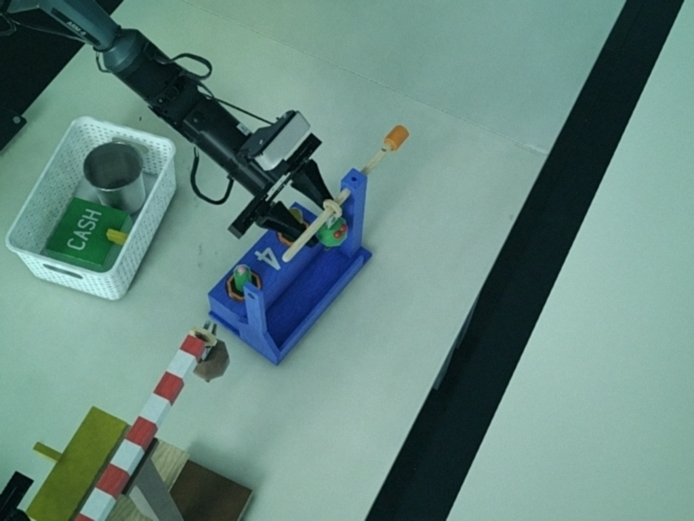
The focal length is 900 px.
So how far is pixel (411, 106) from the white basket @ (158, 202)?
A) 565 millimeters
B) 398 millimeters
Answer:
B) 398 millimeters
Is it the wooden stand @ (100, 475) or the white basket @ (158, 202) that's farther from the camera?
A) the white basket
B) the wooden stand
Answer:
A) the white basket
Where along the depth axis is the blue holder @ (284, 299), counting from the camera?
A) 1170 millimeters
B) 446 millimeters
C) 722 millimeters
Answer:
A) 1170 millimeters
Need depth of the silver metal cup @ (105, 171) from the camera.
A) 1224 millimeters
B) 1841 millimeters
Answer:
A) 1224 millimeters
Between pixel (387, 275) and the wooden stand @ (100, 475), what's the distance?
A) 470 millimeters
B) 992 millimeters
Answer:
A) 470 millimeters
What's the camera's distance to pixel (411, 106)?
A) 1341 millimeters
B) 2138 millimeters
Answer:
A) 1341 millimeters
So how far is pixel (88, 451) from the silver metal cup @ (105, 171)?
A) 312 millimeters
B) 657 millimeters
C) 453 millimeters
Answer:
C) 453 millimeters
